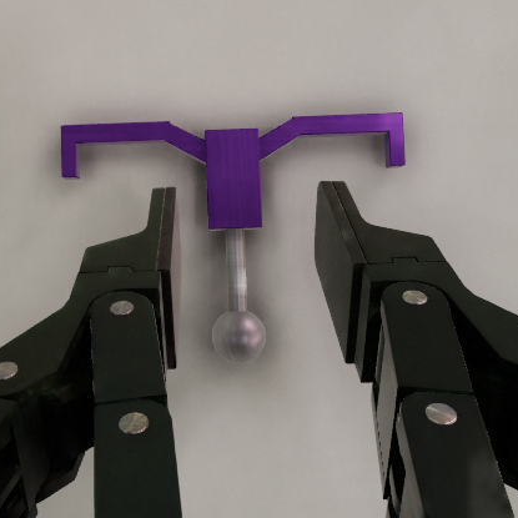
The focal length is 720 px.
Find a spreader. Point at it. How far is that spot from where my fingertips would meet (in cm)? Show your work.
Where the fingertips would meet: at (247, 220), depth ≈ 16.6 cm
Spreader: at (244, 150), depth ≈ 18.7 cm
Ahead = object depth − fingertip depth = 18.7 − 16.6 = 2.1 cm
Right of the fingertips ≈ 0.1 cm
Down from the fingertips ≈ -1.8 cm
Distance = √(ahead² + right² + down²) = √(2.1² + 0.1² + (-1.8)²) = 2.8 cm
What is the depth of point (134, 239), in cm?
13.7
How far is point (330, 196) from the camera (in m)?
0.150
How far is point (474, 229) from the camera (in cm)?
19.5
